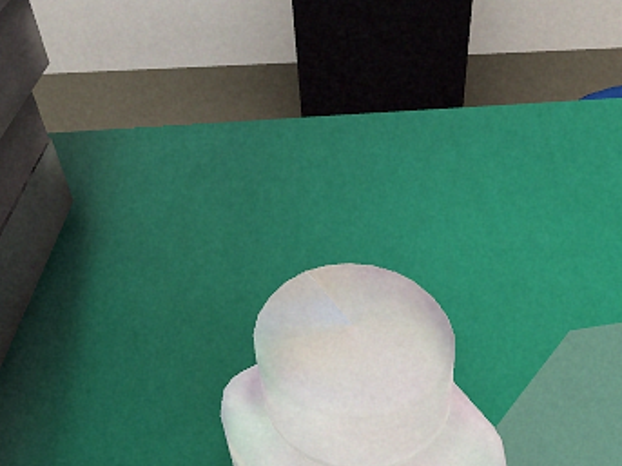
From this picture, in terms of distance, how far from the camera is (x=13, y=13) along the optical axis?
0.264m

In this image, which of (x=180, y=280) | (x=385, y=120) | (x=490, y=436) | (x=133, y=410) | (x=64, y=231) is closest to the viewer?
(x=490, y=436)

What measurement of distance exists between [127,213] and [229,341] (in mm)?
91

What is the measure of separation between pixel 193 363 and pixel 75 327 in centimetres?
5.2

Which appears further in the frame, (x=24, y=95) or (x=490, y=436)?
(x=24, y=95)

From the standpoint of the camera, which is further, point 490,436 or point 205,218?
point 205,218

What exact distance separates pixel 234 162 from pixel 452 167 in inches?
4.06

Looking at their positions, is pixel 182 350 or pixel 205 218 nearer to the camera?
pixel 182 350

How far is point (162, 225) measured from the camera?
13.07 inches

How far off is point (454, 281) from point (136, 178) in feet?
0.517

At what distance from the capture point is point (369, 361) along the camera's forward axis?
14.5 cm

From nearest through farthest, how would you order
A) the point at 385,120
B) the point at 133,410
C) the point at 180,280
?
the point at 133,410, the point at 180,280, the point at 385,120

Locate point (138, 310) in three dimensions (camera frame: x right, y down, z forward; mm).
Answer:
(-68, 31, 297)

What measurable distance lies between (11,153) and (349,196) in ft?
0.470

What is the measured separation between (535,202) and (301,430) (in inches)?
8.46

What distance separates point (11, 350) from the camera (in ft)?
0.937

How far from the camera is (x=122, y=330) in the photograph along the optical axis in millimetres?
290

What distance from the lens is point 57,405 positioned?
267 millimetres

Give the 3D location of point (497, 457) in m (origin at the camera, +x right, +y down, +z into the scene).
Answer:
(0.041, 0.049, 0.166)

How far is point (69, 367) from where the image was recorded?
0.279 meters

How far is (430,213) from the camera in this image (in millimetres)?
329

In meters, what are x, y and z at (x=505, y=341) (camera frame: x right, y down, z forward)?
(0.071, 0.040, 0.278)

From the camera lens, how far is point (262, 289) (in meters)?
0.302
